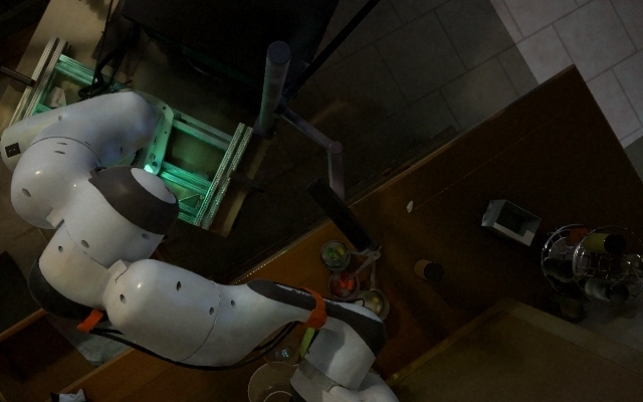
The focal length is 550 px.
Now find how far the spot at pixel 330,29 is from the metal measuring cups at pixel 326,263. Use feet. Use a full sentence. Answer: The segment joining the metal measuring cups at pixel 326,263 and the spot at pixel 330,29 has a length of 4.0 ft.
Which is the far one, the spot at pixel 420,326 or the spot at pixel 445,52? Use a full sentence. Answer: From the camera's viewpoint, the farther of the spot at pixel 420,326 and the spot at pixel 445,52 is the spot at pixel 445,52.
Compare the depth of the open box at pixel 522,229 and the spot at pixel 290,230. Which is farther? Use a full sentence. Answer: Of the pair the open box at pixel 522,229 and the spot at pixel 290,230, the one farther out is the spot at pixel 290,230.
distance from camera to the spot at pixel 33,341? Use feet. Use a full sentence. Answer: The spot at pixel 33,341 has a depth from the camera of 4.7 ft.
Which lies at a shorter distance from the camera: the wire rack at pixel 566,246 or the spot at pixel 330,29? Use a full sentence. Answer: Looking at the wire rack at pixel 566,246 and the spot at pixel 330,29, what sits nearer the lens is the wire rack at pixel 566,246.
please estimate depth for the metal measuring cups at pixel 326,263
Use feet. Use a full sentence. Answer: The range from the camera to the metal measuring cups at pixel 326,263 is 4.2 ft.
From the camera, how far is the spot at pixel 523,253? Use feet. Use a full sentence. Answer: Looking through the camera, the spot at pixel 523,253 is about 4.4 ft away.
Estimate the camera's range to the spot at pixel 50,324. Use feet. Use a full sentence. Answer: Judging by eye, the spot at pixel 50,324 is 4.7 ft from the camera.
